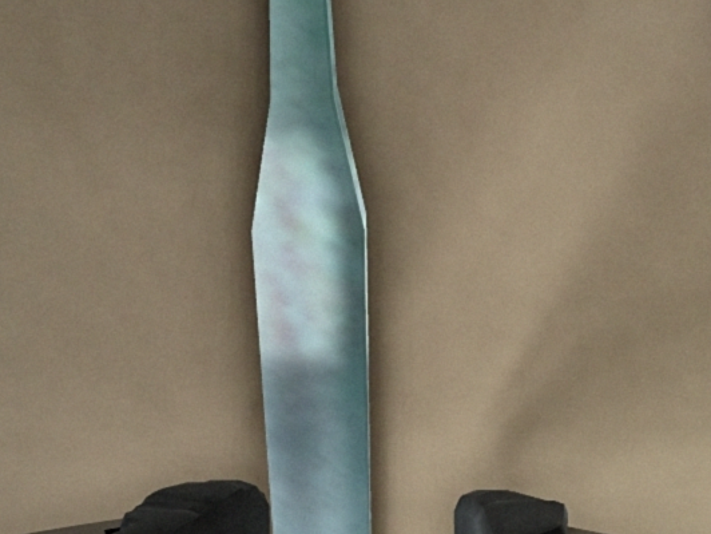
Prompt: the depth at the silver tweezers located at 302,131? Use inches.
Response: 4.7in.

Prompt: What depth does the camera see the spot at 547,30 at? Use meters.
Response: 0.121m.

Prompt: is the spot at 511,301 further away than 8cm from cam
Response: Yes.

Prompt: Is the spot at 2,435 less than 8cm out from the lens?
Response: No.

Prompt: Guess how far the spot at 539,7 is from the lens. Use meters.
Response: 0.121m.

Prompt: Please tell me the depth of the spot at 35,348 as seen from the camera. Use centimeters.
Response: 13.5cm.

